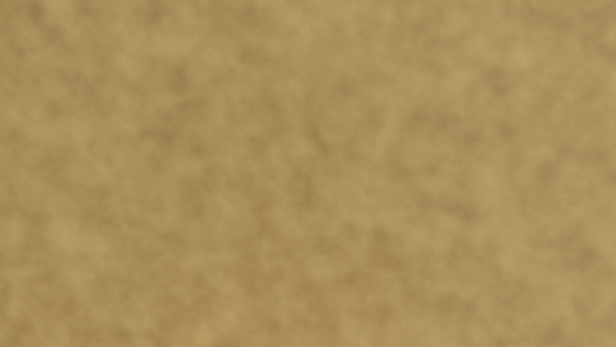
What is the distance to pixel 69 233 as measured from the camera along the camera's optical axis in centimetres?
33.7

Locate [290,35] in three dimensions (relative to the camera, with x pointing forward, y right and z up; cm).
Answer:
(31.1, -0.3, 2.3)

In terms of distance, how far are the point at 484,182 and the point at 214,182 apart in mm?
48

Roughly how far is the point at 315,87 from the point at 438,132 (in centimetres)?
2.2

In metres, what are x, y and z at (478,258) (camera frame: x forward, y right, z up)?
(0.319, 0.029, -0.015)

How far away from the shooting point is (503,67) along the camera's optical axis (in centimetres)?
30.4

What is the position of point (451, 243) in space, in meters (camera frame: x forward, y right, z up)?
(0.319, 0.024, -0.012)

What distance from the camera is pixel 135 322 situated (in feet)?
1.12

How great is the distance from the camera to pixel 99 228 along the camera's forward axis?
33.5cm

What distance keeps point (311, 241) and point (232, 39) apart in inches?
1.52

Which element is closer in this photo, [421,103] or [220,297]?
[421,103]

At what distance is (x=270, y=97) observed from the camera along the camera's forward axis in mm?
317

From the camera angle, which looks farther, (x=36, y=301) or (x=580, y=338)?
(x=36, y=301)

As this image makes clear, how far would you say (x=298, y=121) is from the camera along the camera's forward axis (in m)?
0.32

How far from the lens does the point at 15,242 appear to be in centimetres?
34.1

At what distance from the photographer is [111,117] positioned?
326mm

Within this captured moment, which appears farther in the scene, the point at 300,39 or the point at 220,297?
the point at 220,297

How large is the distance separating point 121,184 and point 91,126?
0.01m

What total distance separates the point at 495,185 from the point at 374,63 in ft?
0.10

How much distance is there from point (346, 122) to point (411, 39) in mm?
19

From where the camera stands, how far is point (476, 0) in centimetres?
30.1
